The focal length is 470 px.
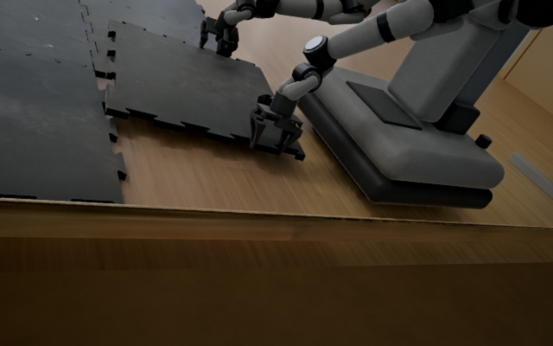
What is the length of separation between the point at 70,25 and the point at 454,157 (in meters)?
1.076

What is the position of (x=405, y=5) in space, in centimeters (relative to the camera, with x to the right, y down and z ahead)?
(25.5, -33.0, 92.2)

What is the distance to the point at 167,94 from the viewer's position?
3.615 ft

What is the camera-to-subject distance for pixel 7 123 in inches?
33.13

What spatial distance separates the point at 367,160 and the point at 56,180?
28.06 inches

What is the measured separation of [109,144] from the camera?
921 mm

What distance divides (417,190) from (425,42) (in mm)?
397

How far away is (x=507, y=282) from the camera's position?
3.998 ft

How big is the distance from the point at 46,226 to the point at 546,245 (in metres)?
1.495

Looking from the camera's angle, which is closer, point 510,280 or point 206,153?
point 206,153

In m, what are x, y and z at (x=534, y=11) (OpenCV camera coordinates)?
(0.559, -0.349, 1.013)

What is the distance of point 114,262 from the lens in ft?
2.374

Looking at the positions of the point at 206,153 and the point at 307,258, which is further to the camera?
the point at 206,153

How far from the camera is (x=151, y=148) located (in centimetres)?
100.4

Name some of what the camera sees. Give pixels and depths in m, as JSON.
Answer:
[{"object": "dark interlocking floor tile", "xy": [187, 90], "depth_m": 1.165}]

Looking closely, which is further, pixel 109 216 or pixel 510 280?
pixel 510 280

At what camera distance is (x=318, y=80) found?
3.461ft

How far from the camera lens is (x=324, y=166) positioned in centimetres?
128.8
